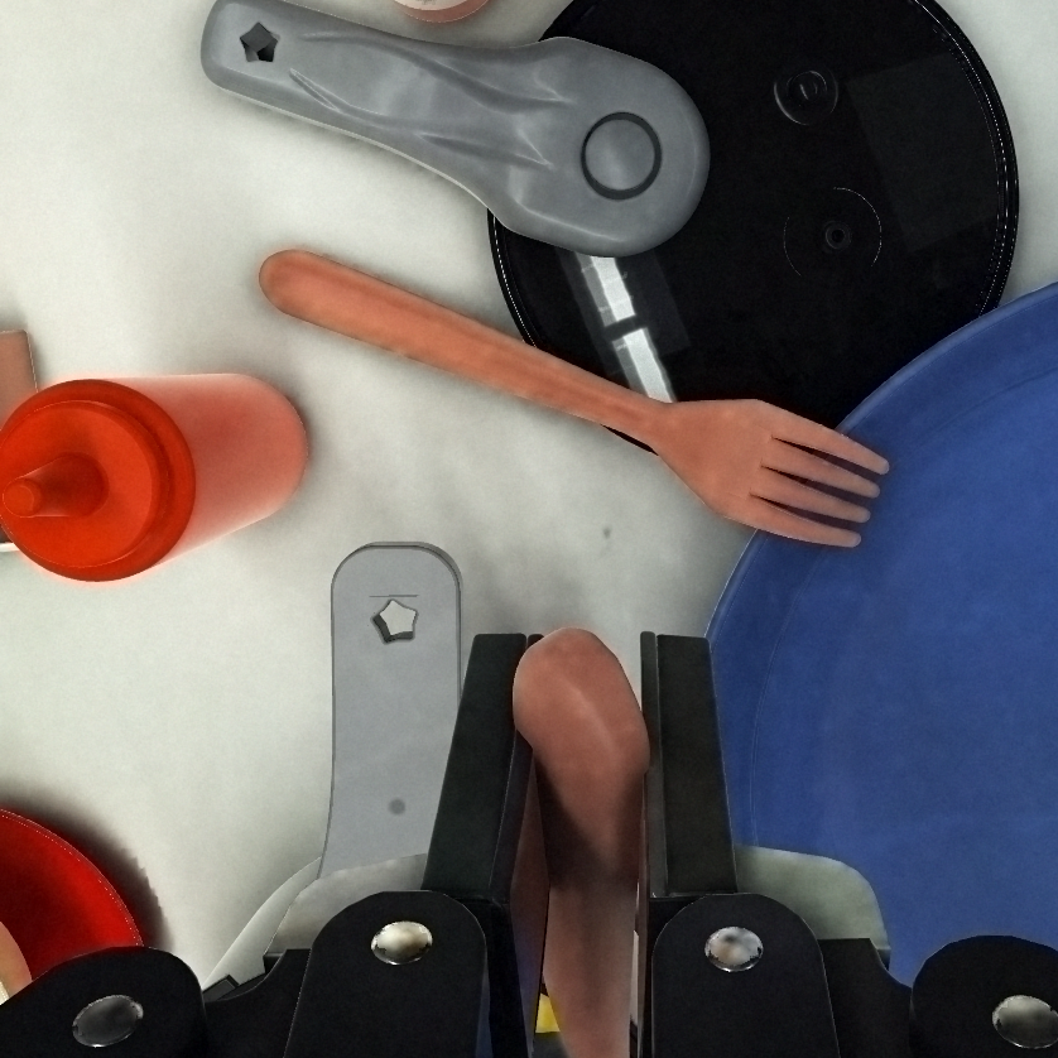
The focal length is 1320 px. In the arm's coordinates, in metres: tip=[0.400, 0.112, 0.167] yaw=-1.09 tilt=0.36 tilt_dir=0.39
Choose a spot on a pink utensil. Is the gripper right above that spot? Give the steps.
Pink utensil: at (737, 436)
Spot straight below the gripper: (597, 522)
Gap right in the image ≈ 0.029 m
Gap up in the image ≈ 0.023 m
Image right, in the arm's axes = (cos(yaw), sin(yaw)) = (cos(-1.09), sin(-1.09)) = (0.462, -0.887)
Image up, in the arm's axes = (-sin(yaw), cos(yaw)) = (0.887, 0.462)
Move = gap right × image right + gap up × image up = 0.029 × (0.462, -0.887) + 0.023 × (0.887, 0.462) = (0.034, -0.015) m
Target = tip + move = (0.400, 0.112) + (0.034, -0.015) = (0.434, 0.097) m
Distance to move = √(0.034² + (-0.015)²) = 0.037 m
Lined up (within 0.02 m)? 0.037 ≥ 0.02, so no
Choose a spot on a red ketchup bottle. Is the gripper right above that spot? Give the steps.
Red ketchup bottle: at (82, 472)
Spot straight below the gripper: (597, 522)
Gap right in the image ≈ -0.082 m
Gap up in the image ≈ 0.020 m
Image right, in the arm's axes = (cos(yaw), sin(yaw)) = (cos(-1.09), sin(-1.09)) = (0.462, -0.887)
Image up, in the arm's axes = (-sin(yaw), cos(yaw)) = (0.887, 0.462)
Move = gap right × image right + gap up × image up = -0.082 × (0.462, -0.887) + 0.020 × (0.887, 0.462) = (-0.020, 0.082) m
Target = tip + move = (0.400, 0.112) + (-0.020, 0.082) = (0.380, 0.194) m
Distance to move = √((-0.020)² + 0.082²) = 0.084 m
Lined up (within 0.02 m)? 0.084 ≥ 0.02, so no
